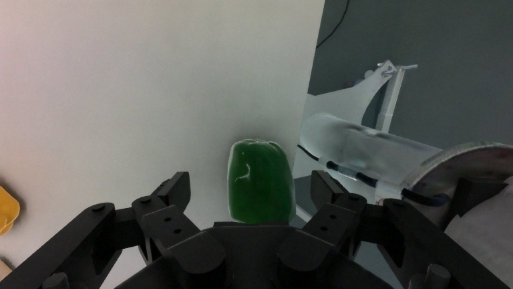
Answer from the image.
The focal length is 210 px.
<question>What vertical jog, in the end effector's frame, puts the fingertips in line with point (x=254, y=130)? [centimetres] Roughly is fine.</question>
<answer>Up: 2 centimetres</answer>
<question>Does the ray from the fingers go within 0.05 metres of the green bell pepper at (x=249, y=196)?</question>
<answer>Yes</answer>
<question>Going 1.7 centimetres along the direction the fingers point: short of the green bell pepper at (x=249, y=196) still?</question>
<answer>Yes</answer>
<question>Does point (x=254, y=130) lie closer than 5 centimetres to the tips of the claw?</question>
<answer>No</answer>
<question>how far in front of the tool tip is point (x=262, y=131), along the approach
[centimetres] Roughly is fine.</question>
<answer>Approximately 10 centimetres</answer>
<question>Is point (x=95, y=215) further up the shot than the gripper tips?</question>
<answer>No</answer>
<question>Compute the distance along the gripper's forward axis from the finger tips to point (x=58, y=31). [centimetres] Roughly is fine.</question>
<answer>Approximately 10 centimetres</answer>
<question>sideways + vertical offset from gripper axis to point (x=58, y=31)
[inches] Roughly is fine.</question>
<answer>Left: 8 inches; up: 5 inches</answer>
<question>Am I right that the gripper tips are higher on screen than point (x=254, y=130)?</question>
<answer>No</answer>
